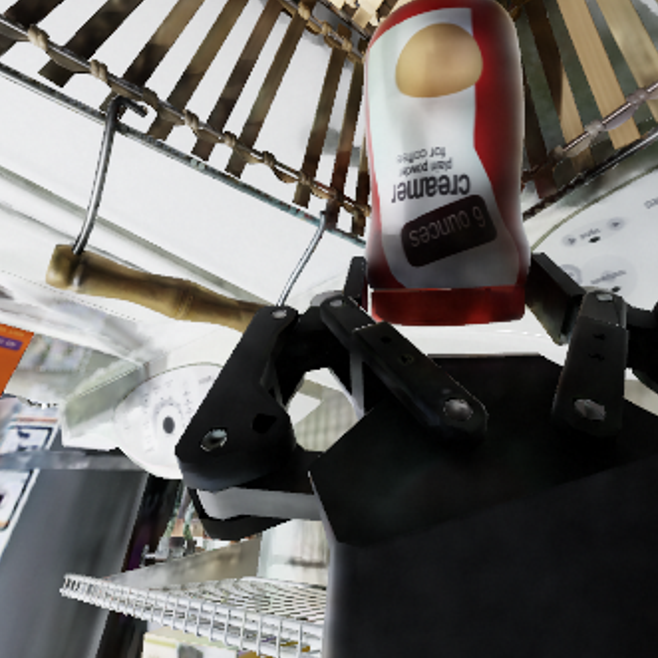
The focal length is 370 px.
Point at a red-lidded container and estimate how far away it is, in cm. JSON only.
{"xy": [456, 118], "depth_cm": 13.3}
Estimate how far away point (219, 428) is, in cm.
7.8
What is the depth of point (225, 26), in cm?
16.4
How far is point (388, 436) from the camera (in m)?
0.078
